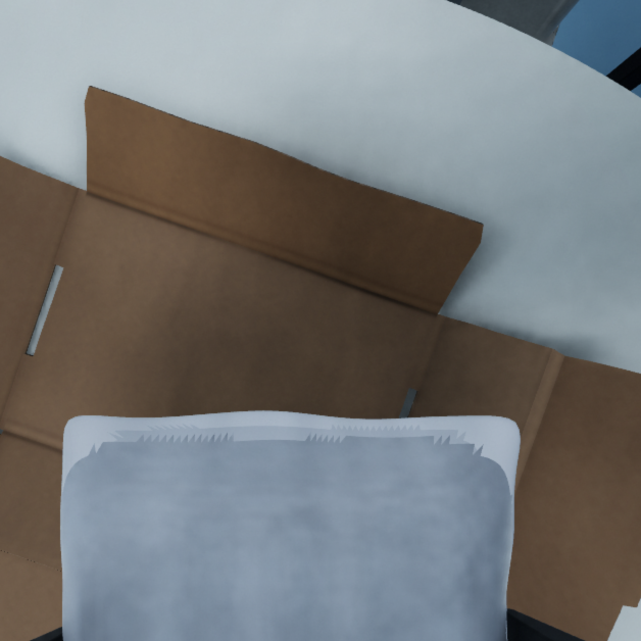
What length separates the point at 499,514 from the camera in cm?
6.8

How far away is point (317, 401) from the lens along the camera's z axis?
16.5 cm

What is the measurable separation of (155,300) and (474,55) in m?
0.157

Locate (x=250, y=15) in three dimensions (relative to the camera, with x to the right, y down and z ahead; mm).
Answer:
(-28, -119, 168)

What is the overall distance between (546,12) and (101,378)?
827 mm

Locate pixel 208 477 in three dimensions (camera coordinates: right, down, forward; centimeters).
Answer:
(-1.8, 2.5, 6.7)

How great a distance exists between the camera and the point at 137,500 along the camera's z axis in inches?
2.55

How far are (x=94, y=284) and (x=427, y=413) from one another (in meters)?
0.138

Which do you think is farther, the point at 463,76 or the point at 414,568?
the point at 463,76

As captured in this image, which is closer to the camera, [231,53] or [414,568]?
[414,568]

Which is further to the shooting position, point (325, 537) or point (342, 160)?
point (342, 160)

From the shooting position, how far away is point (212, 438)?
7.3cm

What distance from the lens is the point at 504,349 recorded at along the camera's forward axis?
15.8cm

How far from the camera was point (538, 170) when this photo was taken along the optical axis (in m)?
0.171

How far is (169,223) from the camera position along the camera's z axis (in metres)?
0.163

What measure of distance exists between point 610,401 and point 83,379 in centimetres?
18.7

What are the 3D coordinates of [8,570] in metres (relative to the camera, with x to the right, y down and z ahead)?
(-0.114, 0.092, 0.149)

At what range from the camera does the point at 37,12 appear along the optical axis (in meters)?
0.165

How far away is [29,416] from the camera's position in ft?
0.527

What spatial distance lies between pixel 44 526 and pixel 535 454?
18.1cm
